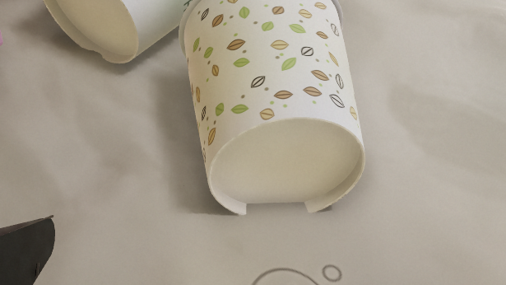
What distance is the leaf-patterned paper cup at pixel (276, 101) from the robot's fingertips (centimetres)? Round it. It's 7cm.
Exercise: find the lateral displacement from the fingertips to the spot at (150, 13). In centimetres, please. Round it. About 6cm to the left, I think.
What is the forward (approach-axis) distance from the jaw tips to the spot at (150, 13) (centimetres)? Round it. 13cm more.
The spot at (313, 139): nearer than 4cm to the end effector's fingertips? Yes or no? no
